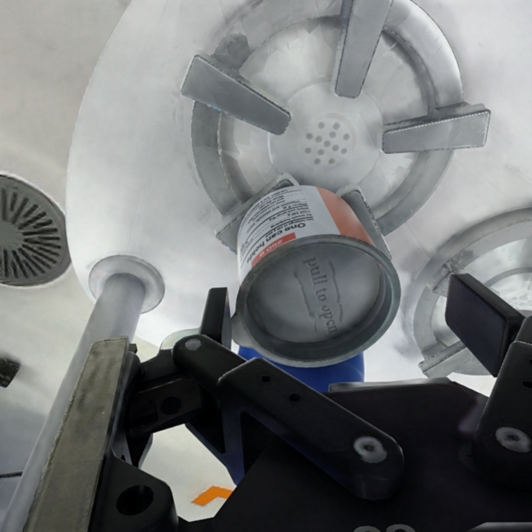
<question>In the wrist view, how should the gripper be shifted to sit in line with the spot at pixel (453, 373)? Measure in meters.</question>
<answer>0.120 m to the right, then 0.122 m down.</answer>
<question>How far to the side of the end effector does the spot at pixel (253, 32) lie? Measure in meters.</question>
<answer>0.032 m to the left.</answer>
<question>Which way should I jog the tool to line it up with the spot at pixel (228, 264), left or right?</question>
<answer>Left.</answer>
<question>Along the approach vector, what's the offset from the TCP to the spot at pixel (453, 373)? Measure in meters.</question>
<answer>0.101 m.</answer>
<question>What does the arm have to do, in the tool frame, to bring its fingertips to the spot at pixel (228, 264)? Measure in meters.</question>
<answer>0.048 m to the left, then 0.019 m down, then 0.076 m forward.</answer>
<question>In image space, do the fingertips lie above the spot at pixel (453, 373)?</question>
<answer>Yes.</answer>
